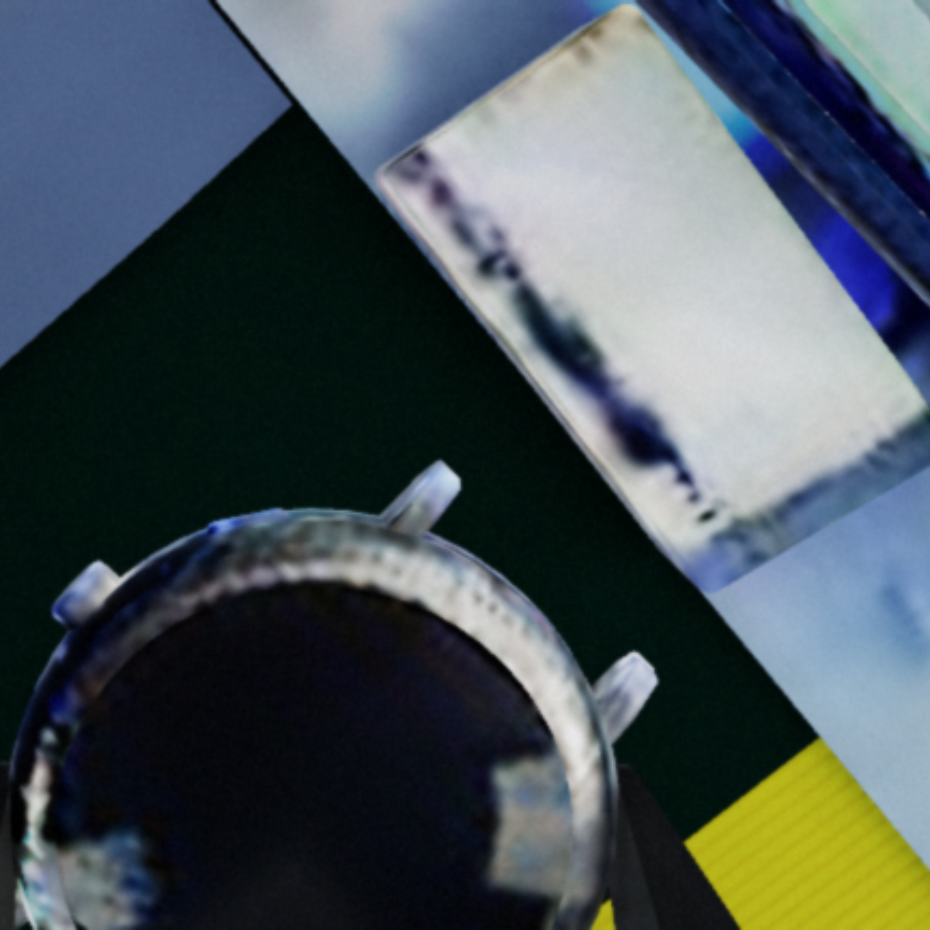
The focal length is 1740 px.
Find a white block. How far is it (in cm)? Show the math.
Pixel: (677, 321)
Endpoints: (497, 84), (824, 527)
Span in the image = √((824 − 497)² + (527 − 84)²) = 551 px
True span ≈ 5.8 cm
Depth = focal length × true span / span in the image = 1740 × 5.8 / 551 = 18.3 cm
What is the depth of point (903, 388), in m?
0.18
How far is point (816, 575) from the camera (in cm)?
21.1
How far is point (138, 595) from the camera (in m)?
0.12
